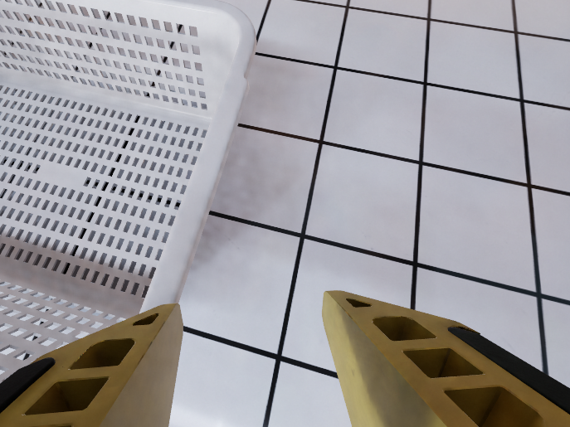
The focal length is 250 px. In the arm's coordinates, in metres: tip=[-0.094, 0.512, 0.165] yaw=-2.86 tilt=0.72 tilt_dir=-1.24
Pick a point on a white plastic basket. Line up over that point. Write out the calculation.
White plastic basket: at (235, 46)
Going straight down, the gripper lands at: (256, 288)
Gap right in the image ≈ -0.004 m
Gap up in the image ≈ 0.168 m
Image right, in the arm's axes = (cos(yaw), sin(yaw)) = (cos(-2.86), sin(-2.86)) = (-0.961, -0.278)
Image up, in the arm's axes = (-sin(yaw), cos(yaw)) = (0.278, -0.961)
Move = gap right × image right + gap up × image up = -0.004 × (-0.961, -0.278) + 0.168 × (0.278, -0.961) = (0.051, -0.160) m
New position = tip + move = (-0.094, 0.512) + (0.051, -0.160) = (-0.043, 0.352) m
Distance to move = √(0.051² + (-0.160)²) = 0.168 m
Lined up to begin with (within 0.02 m)? 0.168 ≥ 0.02, so no
